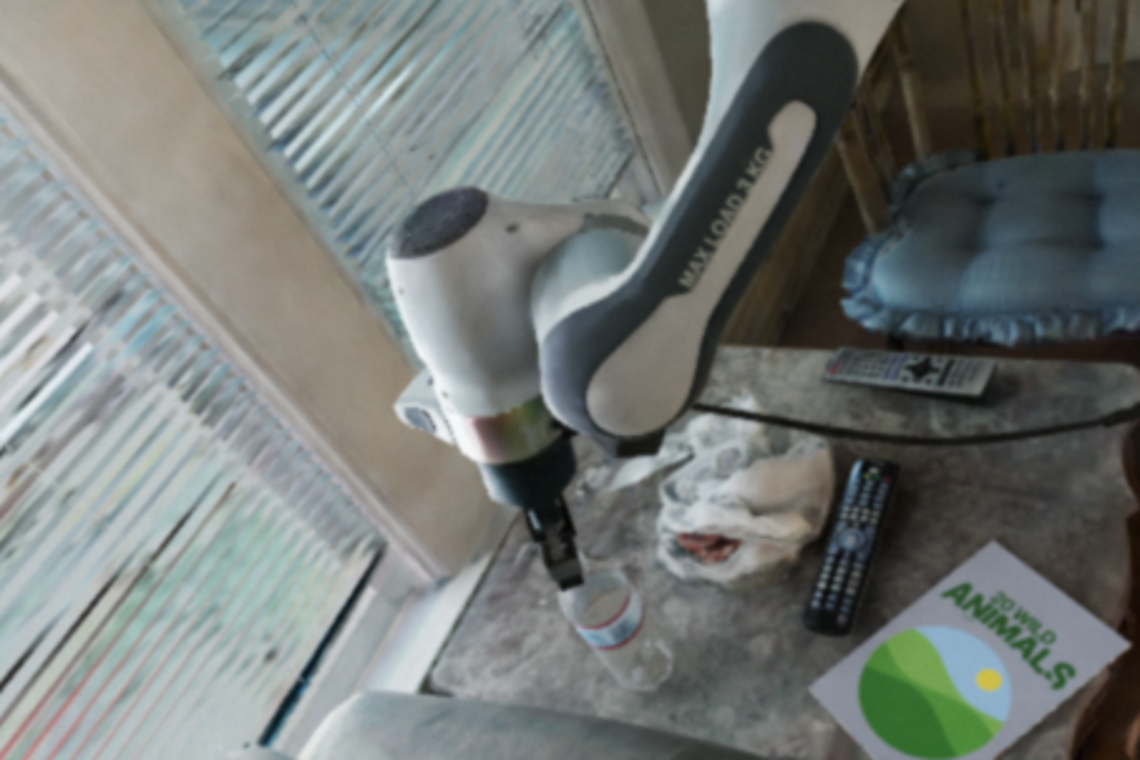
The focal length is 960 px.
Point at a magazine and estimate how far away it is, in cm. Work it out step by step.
Position in the image: (924, 698)
Endpoints: (866, 752), (1060, 591)
Span in the image = sqrt((1060 - 866)^2 + (752 - 591)^2) = 252 px
True span ≈ 22.8 cm
Distance = focal length * true span / span in the image = 960 * 22.8 / 252 = 86.9 cm
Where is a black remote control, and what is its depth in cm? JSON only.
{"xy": [841, 547], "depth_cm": 93.8}
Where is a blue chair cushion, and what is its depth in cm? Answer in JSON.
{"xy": [975, 225], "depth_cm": 136.9}
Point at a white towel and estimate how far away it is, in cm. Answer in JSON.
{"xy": [731, 537], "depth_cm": 97.5}
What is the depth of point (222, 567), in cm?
94.4
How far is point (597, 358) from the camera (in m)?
0.54
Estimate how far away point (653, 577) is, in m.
1.04
